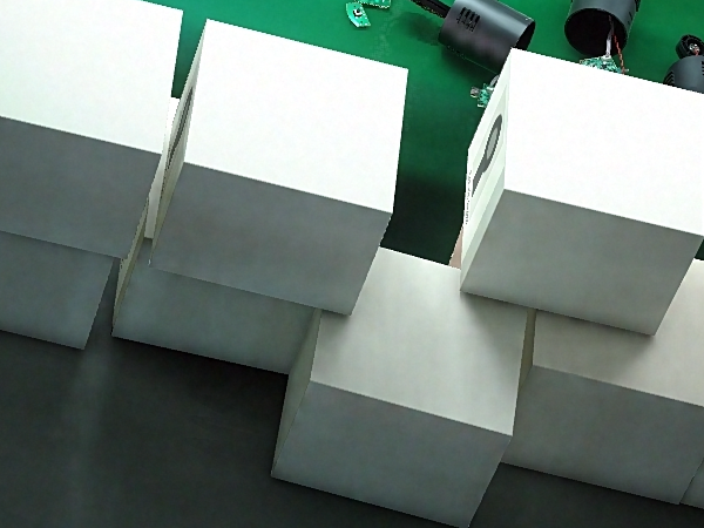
### How much distance separates the camera from the dark grey cylindrical housing at pixel [467, 33]?
1. 8.32 m 2. 13.63 m 3. 3.10 m 4. 5.08 m
3

### Can you tell how far the white carton at pixel [97, 75] is from the camera?
1. 1.87 m 2. 1.31 m 3. 2.66 m 4. 0.92 m
3

### Estimate depth: point [671, 137].
1. 1.41 m 2. 2.78 m
2

